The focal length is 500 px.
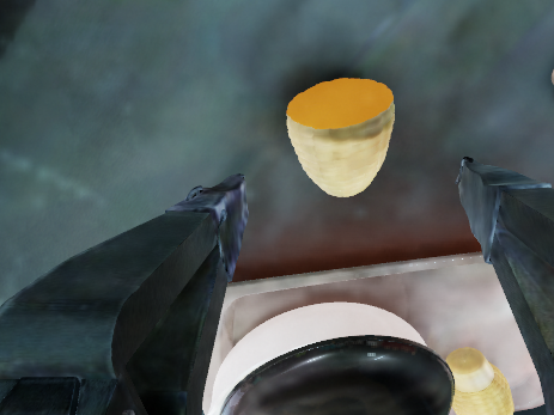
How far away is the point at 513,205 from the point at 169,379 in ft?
0.28

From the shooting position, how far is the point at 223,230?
0.429 feet

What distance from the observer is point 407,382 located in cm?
22.4

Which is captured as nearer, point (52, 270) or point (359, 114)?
point (52, 270)

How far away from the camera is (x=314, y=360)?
21.4cm

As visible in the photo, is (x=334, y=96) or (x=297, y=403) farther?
(x=297, y=403)

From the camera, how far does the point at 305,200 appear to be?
8.47 inches

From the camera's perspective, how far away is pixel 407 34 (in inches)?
6.74

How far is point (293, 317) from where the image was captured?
0.758 ft

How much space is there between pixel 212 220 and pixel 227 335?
0.464ft

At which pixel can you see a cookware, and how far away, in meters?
[365,401], 0.228 meters

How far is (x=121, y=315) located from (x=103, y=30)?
114 mm

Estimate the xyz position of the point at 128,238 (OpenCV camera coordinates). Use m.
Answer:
(-0.031, 0.006, 0.110)

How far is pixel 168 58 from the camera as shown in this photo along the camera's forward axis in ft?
0.56

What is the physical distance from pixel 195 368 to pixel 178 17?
10.9cm

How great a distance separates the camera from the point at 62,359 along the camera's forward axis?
8.1 cm

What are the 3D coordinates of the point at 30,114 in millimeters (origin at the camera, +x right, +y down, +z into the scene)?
(-85, -33, 179)
